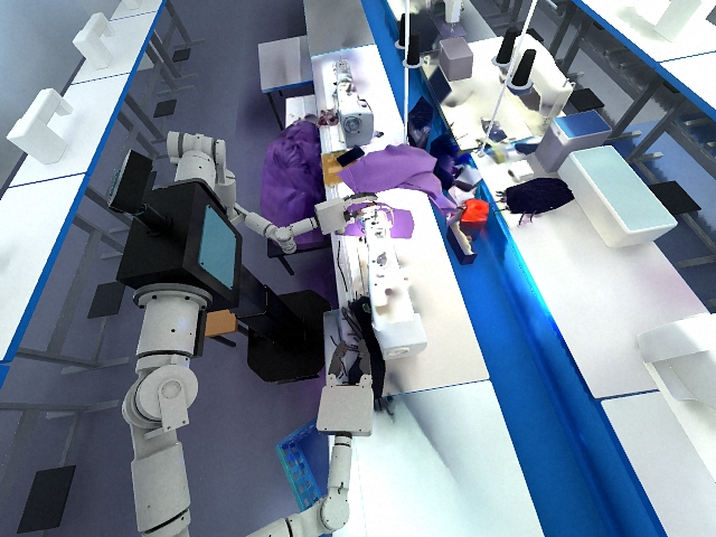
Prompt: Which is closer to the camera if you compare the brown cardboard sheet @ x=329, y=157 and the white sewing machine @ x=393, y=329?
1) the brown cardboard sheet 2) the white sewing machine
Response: 2) the white sewing machine

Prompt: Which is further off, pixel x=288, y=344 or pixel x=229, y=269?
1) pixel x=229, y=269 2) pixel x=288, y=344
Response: 2) pixel x=288, y=344

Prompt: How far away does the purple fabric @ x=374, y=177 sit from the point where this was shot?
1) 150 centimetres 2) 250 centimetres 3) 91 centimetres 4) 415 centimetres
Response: 1) 150 centimetres

